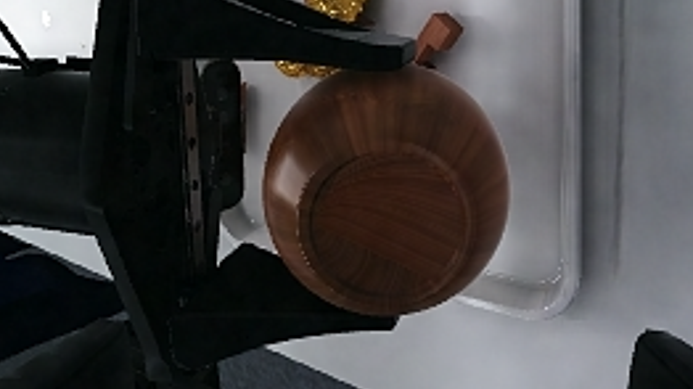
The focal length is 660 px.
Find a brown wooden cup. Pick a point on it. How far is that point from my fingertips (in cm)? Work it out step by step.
Where the fingertips would meet: pixel (383, 373), depth ≈ 11.9 cm
Brown wooden cup: pixel (379, 152), depth ≈ 17.1 cm
Ahead = object depth - fingertip depth = 17.1 - 11.9 = 5.2 cm
Right of the fingertips ≈ -0.2 cm
Down from the fingertips ≈ -4.0 cm
Straight-line distance = √(ahead² + right² + down²) = √(5.2² + (-0.2)² + (-4.0)²) = 6.6 cm
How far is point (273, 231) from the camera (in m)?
0.188
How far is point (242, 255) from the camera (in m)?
0.250
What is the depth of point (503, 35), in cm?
28.7
